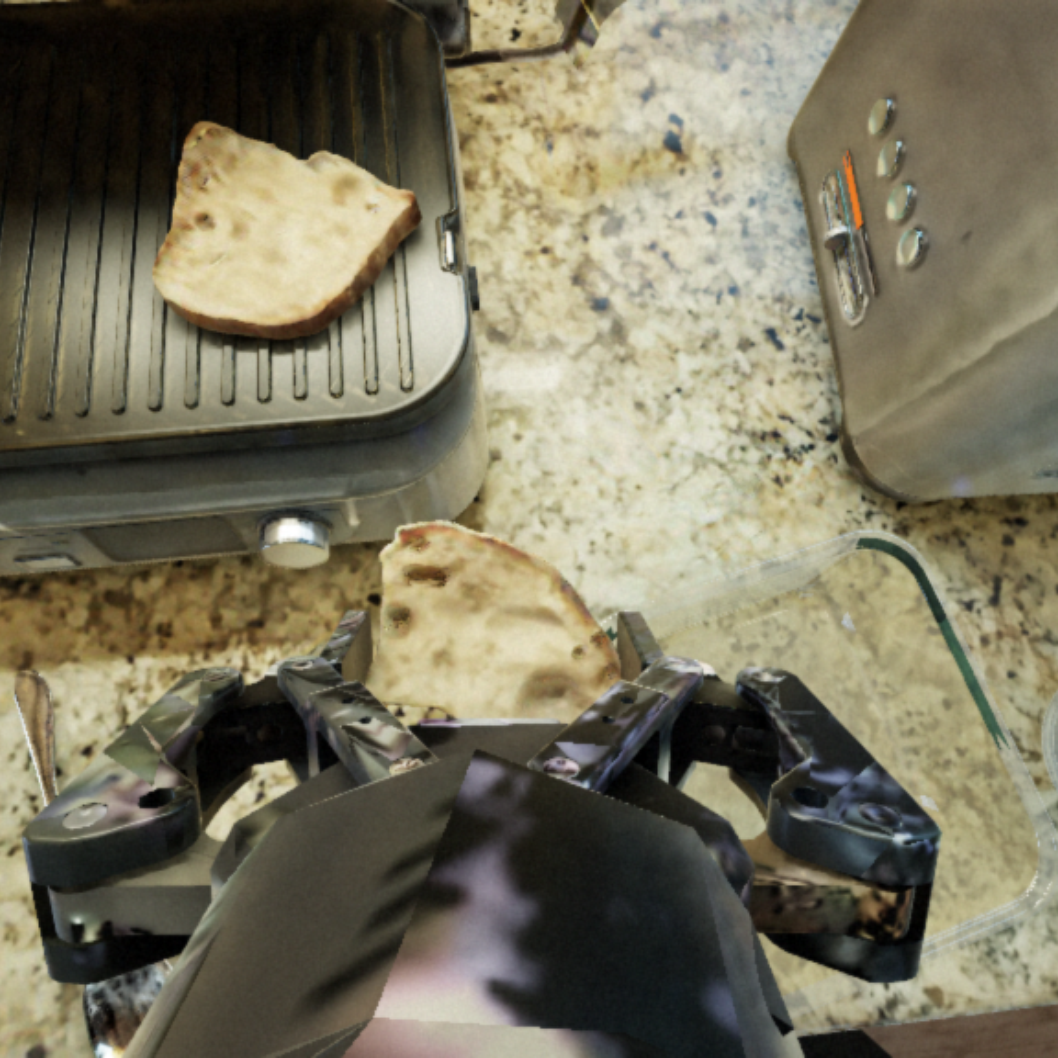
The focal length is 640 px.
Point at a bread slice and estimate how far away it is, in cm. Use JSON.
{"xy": [247, 202], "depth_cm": 26.2}
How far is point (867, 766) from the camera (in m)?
0.11
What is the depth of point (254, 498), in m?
0.27
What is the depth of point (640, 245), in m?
0.38
